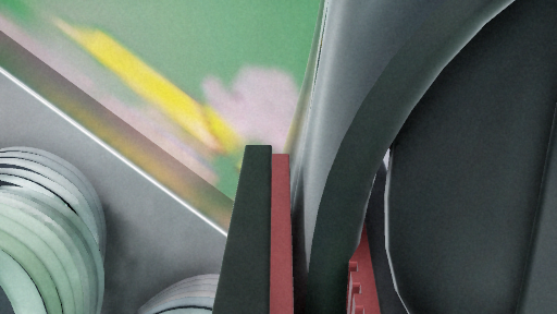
Prompt: What's the depth to pixel <393, 213>? Tell me briefly.
Response: Maybe 3.0 inches.

Prompt: how far is it pixel <53, 272> to pixel <274, 29>
Tell me briefly.
Response: Best guess: 4.5 inches.

Prompt: Estimate the depth separation of pixel <144, 105> relative to pixel <367, 140>. Tell me briefly.
Response: Approximately 7.1 inches.

Prompt: Give the depth of pixel <524, 140> relative to the camera. Tell me briefly.
Response: It's about 2.7 inches away.

Prompt: Determine the distance from pixel <144, 105> to pixel <393, 213>. Tell me briefly.
Response: approx 7.6 inches

Prompt: Which one's further back, pixel <274, 29> or pixel <53, 272>? Tell me briefly.
Response: Pixel <274, 29> is the farther one.

Prompt: Where along the depth axis is pixel <113, 291>, counting from the camera? Tell me briefly.
Response: I'd say 10.1 inches.

